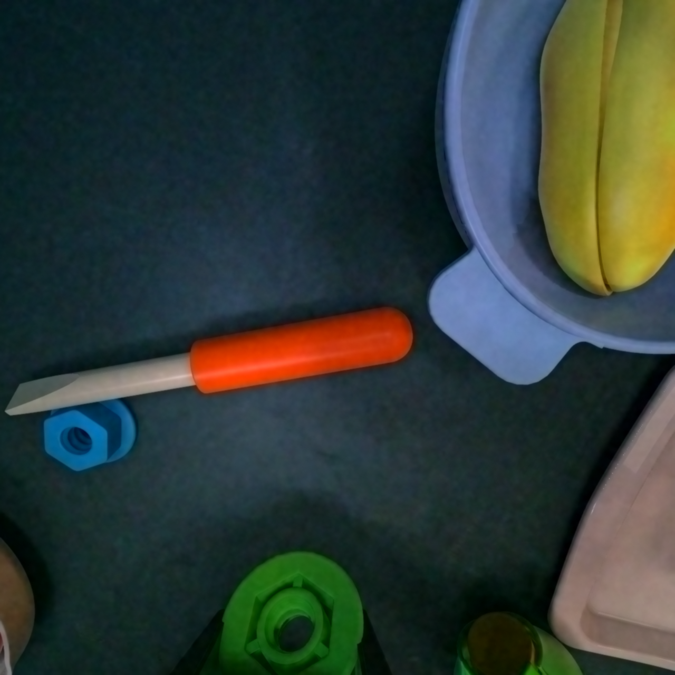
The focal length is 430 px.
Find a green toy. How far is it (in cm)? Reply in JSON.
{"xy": [292, 591], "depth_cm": 10.9}
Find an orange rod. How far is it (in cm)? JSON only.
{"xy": [347, 345], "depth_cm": 14.5}
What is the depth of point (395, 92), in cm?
14.0
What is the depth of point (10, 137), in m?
0.147
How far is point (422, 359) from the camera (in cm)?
16.8
